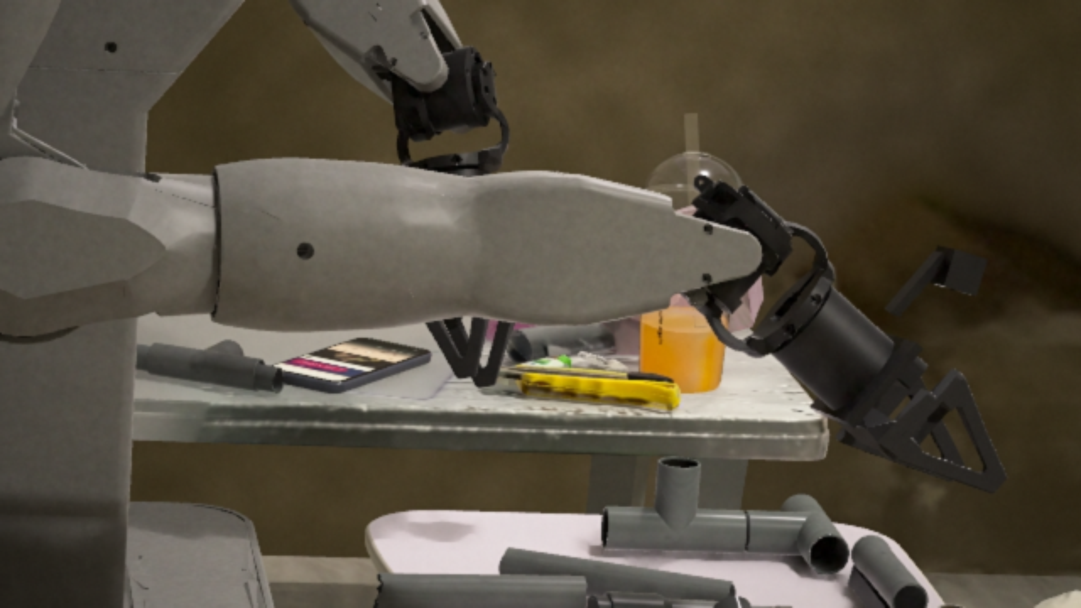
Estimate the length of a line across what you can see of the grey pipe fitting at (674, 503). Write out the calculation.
Actual size: about 6.9 cm
Edge pixels: (673, 552), (676, 457)
Apparent size = sqrt((676 - 673)^2 + (552 - 457)^2) = 95 px
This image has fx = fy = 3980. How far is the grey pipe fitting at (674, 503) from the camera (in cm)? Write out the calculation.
Distance from the camera = focal length * actual size / apparent size = 3980 * 6.9 / 95 = 289.1 cm
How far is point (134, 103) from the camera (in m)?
2.58
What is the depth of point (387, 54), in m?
2.95
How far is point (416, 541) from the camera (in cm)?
288.6
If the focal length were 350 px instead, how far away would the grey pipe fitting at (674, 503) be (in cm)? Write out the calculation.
Distance from the camera = focal length * actual size / apparent size = 350 * 6.9 / 95 = 25.4 cm
